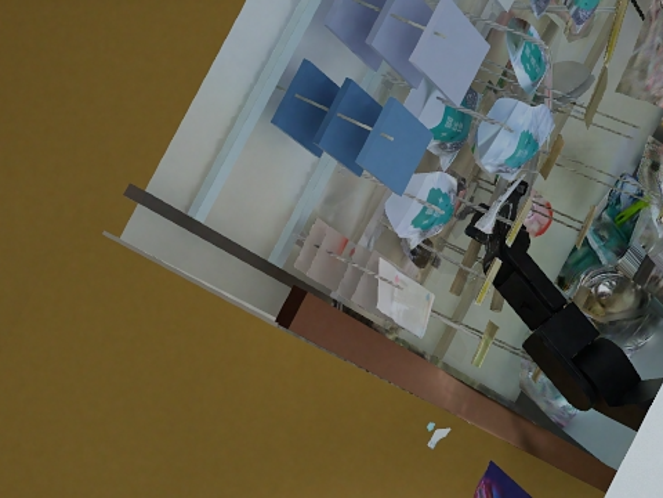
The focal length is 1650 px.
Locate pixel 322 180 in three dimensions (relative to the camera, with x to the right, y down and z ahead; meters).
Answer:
(-0.015, -0.114, 2.752)

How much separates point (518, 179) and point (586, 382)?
0.37m

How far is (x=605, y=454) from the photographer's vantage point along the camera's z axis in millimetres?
3717

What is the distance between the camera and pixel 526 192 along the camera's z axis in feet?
10.38

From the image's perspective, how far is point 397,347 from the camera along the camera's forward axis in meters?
2.56

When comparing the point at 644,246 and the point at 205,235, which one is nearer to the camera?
the point at 205,235

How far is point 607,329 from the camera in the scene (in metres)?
3.80

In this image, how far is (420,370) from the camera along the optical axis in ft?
8.75

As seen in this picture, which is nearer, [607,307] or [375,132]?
[375,132]

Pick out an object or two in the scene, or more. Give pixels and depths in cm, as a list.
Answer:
- white teal packet (529, 134): 270.7 cm
- card (406, 313): 279.5 cm

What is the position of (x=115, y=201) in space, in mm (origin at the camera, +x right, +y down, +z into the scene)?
(-631, -139, 4812)

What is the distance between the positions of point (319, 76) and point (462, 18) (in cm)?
23.6

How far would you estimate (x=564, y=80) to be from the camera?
10.429ft

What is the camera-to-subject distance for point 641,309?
3808 millimetres

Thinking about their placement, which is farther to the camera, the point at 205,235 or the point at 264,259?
the point at 264,259

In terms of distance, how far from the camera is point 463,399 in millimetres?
2867

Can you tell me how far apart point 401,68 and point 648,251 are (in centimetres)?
144.9

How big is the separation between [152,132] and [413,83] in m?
2.30
